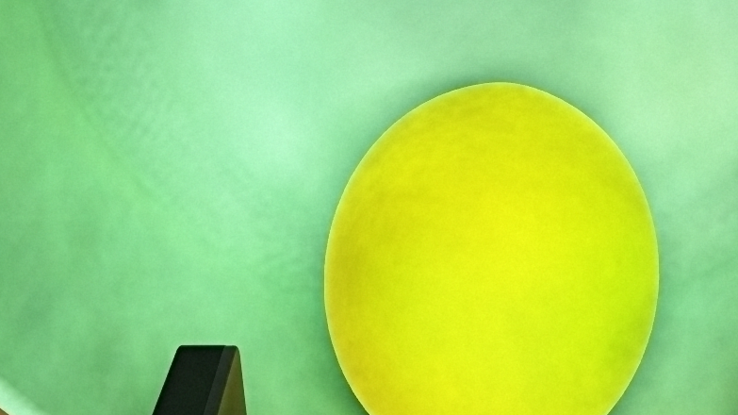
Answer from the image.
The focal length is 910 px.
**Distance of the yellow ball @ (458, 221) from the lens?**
11.6cm

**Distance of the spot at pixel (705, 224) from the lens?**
16.3cm

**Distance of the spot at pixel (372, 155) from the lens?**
13.0cm

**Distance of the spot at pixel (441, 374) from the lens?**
11.9cm

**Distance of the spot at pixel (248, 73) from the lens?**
14.9cm

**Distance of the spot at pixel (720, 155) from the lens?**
15.7cm

